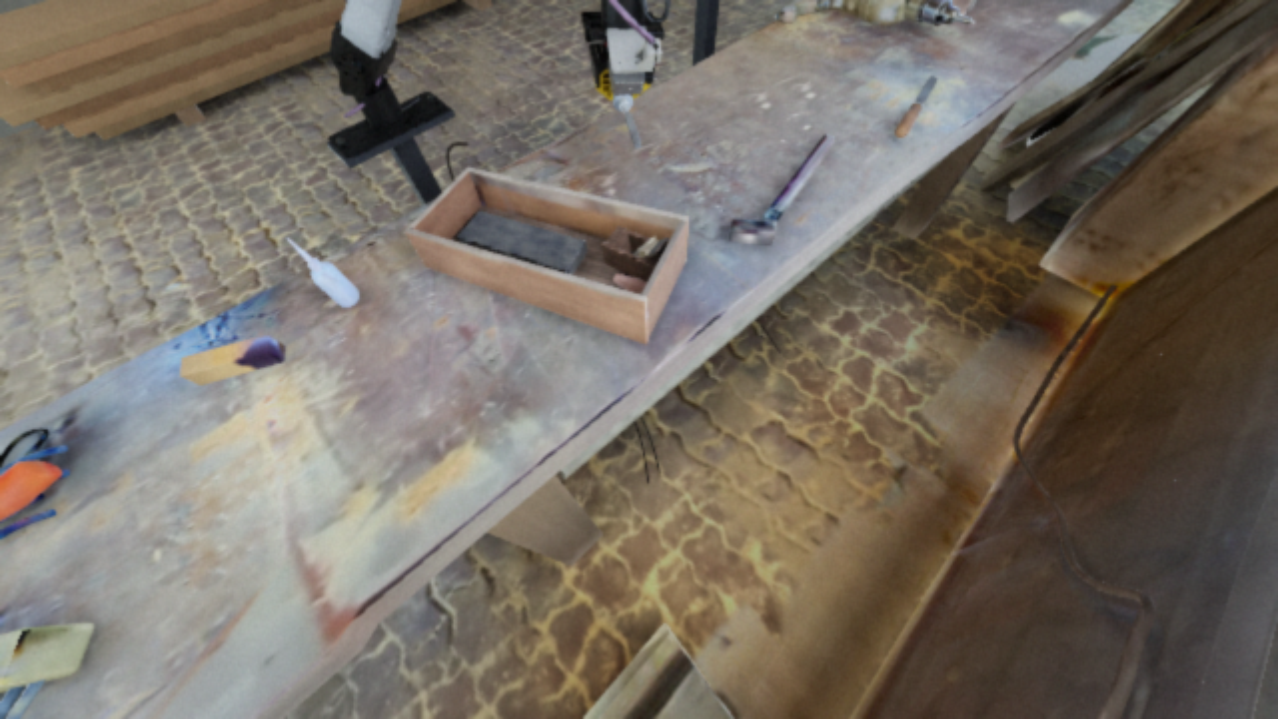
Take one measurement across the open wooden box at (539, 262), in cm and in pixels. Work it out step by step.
Real size ≈ 16.2 cm
Edges: (525, 303), (565, 190)
Size in pixels = sqrt((565 - 525)^2 + (303 - 190)^2) = 120 px
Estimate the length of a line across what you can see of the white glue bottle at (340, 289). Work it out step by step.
Real size ≈ 5.9 cm
Edges: (321, 270), (355, 304)
Size in pixels = sqrt((355 - 321)^2 + (304 - 270)^2) = 48 px
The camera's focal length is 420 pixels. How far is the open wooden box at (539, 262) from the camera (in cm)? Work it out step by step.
Distance = focal length * real size / size in pixels = 420 * 16.2 / 120 = 56.7 cm
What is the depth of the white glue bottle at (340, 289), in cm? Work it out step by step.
Distance = focal length * real size / size in pixels = 420 * 5.9 / 48 = 51.6 cm
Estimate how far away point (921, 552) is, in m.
0.999
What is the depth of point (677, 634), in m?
0.936
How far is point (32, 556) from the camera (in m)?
0.421
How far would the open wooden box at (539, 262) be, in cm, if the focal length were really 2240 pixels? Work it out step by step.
Distance = focal length * real size / size in pixels = 2240 * 16.2 / 120 = 302.4 cm
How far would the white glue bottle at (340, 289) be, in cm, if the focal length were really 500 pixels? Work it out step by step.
Distance = focal length * real size / size in pixels = 500 * 5.9 / 48 = 61.5 cm
